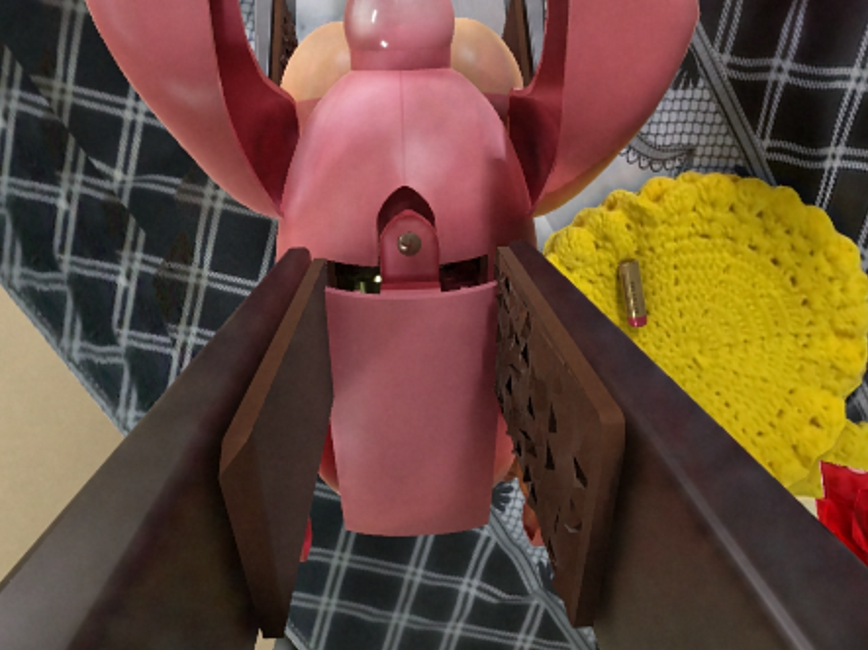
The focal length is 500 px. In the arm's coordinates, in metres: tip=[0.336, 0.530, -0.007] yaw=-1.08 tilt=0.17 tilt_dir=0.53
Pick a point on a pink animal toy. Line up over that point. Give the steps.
Pink animal toy: pixel (328, 173)
Going straight down, the gripper lands at: (410, 292)
Gap right in the image ≈ -0.015 m
Gap up in the image ≈ 0.026 m
Image right, in the arm's axes = (cos(yaw), sin(yaw)) = (cos(-1.08), sin(-1.08)) = (0.471, -0.882)
Image up, in the arm's axes = (-sin(yaw), cos(yaw)) = (0.882, 0.471)
Move = gap right × image right + gap up × image up = -0.015 × (0.471, -0.882) + 0.026 × (0.882, 0.471) = (0.016, 0.025) m
Target = tip + move = (0.336, 0.530) + (0.016, 0.025) = (0.352, 0.555) m
Distance to move = √(0.016² + 0.025²) = 0.030 m
Lined up before the move (within 0.02 m)? 0.030 ≥ 0.02, so no
